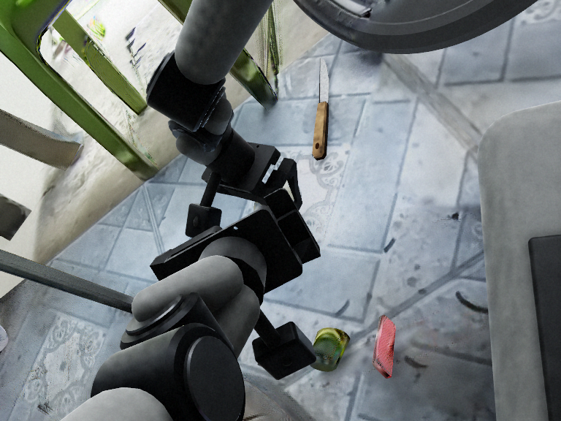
Which is farther from the spot the photo was taken from, the green yellow cylinder at pixel 324,348 or the knife at pixel 322,150? Tell me briefly.

The knife, it's more distant.

Pixel 273,234 or pixel 145,390, farther from camera? Tell me briefly.

Farther: pixel 273,234

How much farther from the camera is pixel 250,186 than pixel 245,243? Tell me briefly.

It's 0.207 m farther away.

What's the length of the vector from the green yellow cylinder at pixel 324,348 to the knife at pixel 322,150? Tell me briefly.

Just about 0.302 m.

Which has more distance from the camera: pixel 275,355 or pixel 176,383? Tell me briefly.

Pixel 275,355, by depth.

How much distance separates the camera from pixel 240,229? Tell me briefly.

0.410 m.

Between pixel 245,243 and pixel 275,355, how far is it? Tell me briefly.

Best guess: 0.098 m.

How far apart are pixel 273,234 and pixel 240,229 in real space, point to point? Tell me briefly.

It's about 0.027 m.

